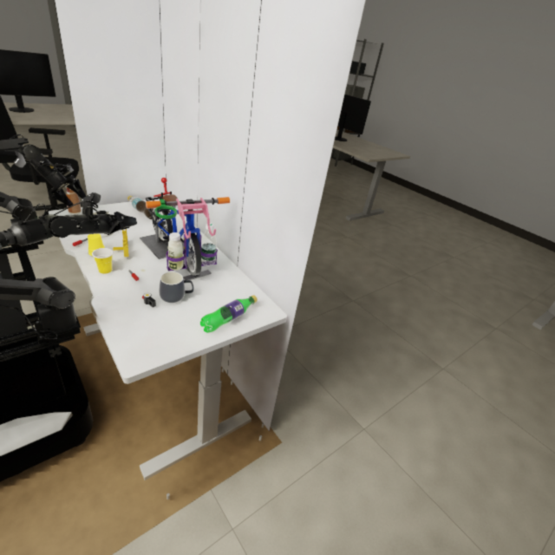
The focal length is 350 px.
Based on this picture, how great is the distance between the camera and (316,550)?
136.2 cm

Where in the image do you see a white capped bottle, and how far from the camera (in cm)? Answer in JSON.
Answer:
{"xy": [176, 241], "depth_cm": 133.7}

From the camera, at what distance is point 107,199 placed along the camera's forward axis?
1.896 m

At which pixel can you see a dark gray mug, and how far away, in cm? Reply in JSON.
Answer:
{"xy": [172, 289], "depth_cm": 125.5}

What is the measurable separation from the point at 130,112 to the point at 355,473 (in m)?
2.043

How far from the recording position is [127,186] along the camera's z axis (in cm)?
191.6

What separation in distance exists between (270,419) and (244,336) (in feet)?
2.145

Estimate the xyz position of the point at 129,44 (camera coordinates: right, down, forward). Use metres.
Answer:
(-0.669, -1.053, 1.588)

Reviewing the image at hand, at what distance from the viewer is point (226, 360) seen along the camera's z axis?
75.79 inches

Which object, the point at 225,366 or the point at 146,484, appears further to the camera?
the point at 225,366

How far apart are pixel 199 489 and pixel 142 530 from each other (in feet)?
0.796

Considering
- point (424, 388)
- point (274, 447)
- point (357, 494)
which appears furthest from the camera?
point (424, 388)

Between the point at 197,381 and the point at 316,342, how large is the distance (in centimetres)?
81.6

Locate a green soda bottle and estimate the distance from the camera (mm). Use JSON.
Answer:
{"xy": [235, 312], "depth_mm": 1236}

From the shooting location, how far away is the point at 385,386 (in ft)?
6.877

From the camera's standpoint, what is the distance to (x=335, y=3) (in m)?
0.849

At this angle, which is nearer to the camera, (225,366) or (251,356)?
(251,356)

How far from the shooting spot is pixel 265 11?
1.042 metres

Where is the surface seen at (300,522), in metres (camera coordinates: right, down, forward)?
(0.094, 1.001, 1.434)

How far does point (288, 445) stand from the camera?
5.583 ft
